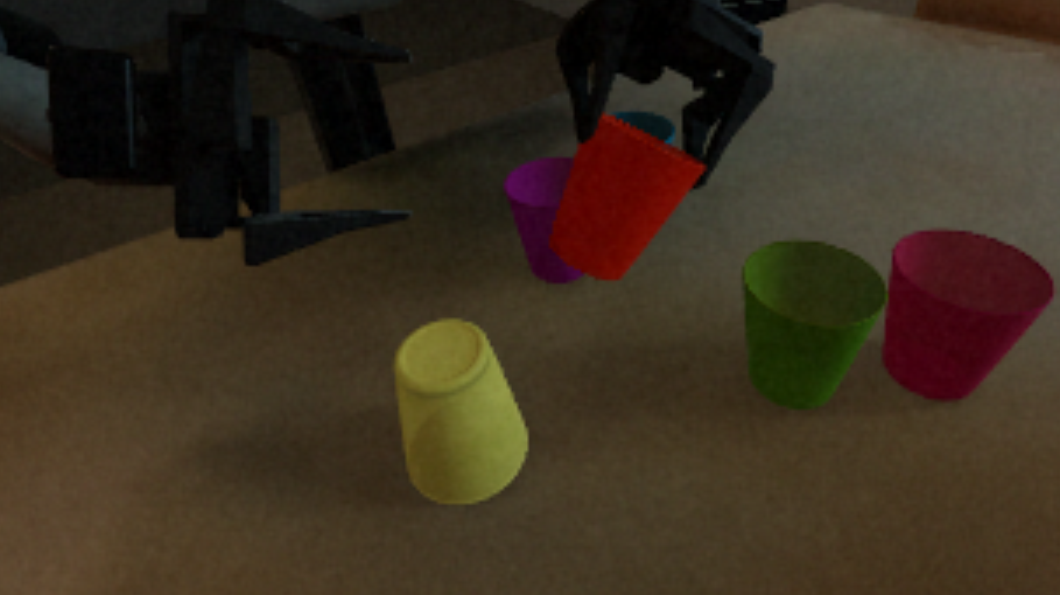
**Tell me how long the yellow plastic cup seen at column 442, row 456 is, end to end. Answer in inches. Format: JSON**
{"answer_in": 4.2}

**Tell me how long the green plastic cup seen at column 823, row 288 is, end to end. Answer in inches. Format: JSON**
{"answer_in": 4.0}

**What would you say the width of the red plastic cup seen at column 613, row 218 is (inches)? Format: JSON**
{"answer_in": 2.4}

**open gripper how much for the yellow plastic cup seen at column 442, row 456 (inches)? Format: JSON**
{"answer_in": 2.4}

**Depth to the pink plastic cup seen at column 1002, row 288, please. Answer in inches. Format: JSON**
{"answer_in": 13.8}

